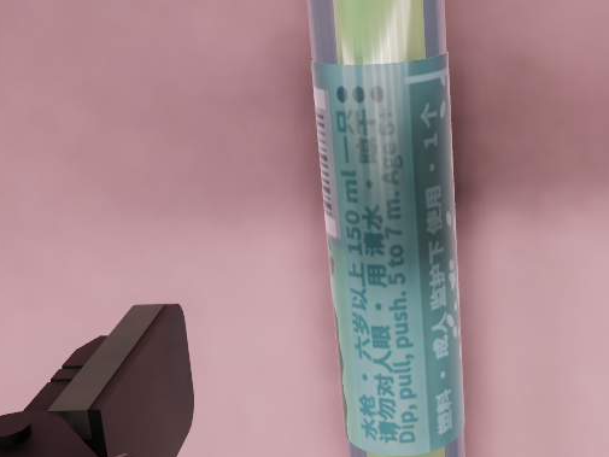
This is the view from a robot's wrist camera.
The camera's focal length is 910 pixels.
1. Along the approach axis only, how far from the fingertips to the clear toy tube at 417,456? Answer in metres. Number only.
0.029
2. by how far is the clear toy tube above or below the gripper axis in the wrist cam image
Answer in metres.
0.041 down
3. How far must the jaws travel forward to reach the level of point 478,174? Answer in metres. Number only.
0.059
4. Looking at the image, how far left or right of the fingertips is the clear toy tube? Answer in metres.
0.005 left
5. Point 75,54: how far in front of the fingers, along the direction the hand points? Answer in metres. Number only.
0.059
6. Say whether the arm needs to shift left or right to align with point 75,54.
left
